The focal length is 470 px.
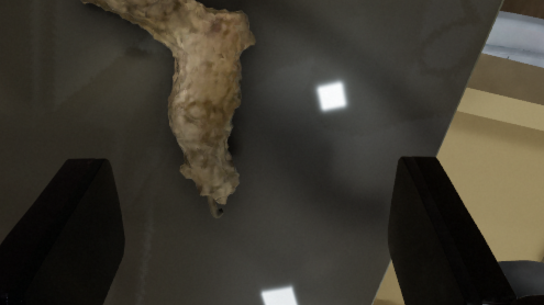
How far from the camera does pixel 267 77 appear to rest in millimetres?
147

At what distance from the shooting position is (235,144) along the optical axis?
0.157 m

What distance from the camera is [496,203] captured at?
363 millimetres

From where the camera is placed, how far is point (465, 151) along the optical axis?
344 millimetres

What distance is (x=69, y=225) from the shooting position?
0.232 feet

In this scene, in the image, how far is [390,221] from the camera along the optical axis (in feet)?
0.308

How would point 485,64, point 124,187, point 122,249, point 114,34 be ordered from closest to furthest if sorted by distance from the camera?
point 122,249 → point 114,34 → point 124,187 → point 485,64

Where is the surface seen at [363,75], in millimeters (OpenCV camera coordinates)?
(28, -24, 146)

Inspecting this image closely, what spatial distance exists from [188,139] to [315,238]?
6.4 cm

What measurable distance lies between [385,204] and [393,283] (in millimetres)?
261

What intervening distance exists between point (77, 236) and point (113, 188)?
0.71 inches

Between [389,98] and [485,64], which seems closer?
[389,98]

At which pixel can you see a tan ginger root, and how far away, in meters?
(201, 75), 0.135 meters

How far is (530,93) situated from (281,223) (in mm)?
156

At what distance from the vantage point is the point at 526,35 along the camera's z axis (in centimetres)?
47.1

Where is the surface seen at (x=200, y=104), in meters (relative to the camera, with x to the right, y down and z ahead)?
(-0.021, -0.014, 0.137)

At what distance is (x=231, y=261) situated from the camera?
179 mm

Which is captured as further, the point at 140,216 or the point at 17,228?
the point at 140,216
